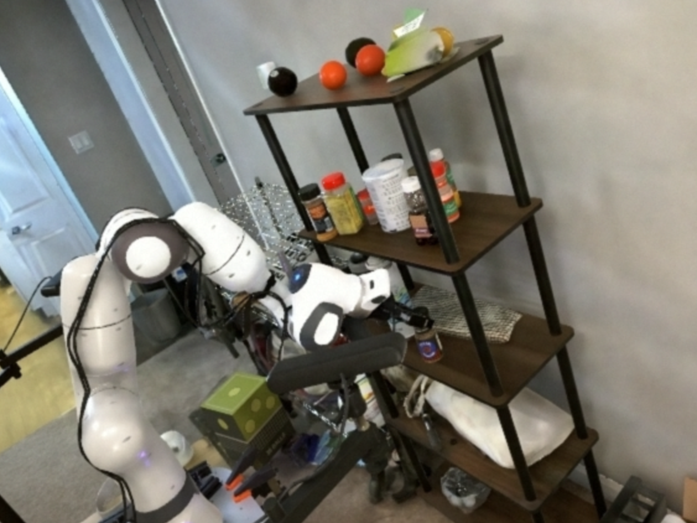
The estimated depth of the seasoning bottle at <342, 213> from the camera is 140 centimetres.
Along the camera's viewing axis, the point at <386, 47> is 151 centimetres out.
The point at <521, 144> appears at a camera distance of 132 centimetres.
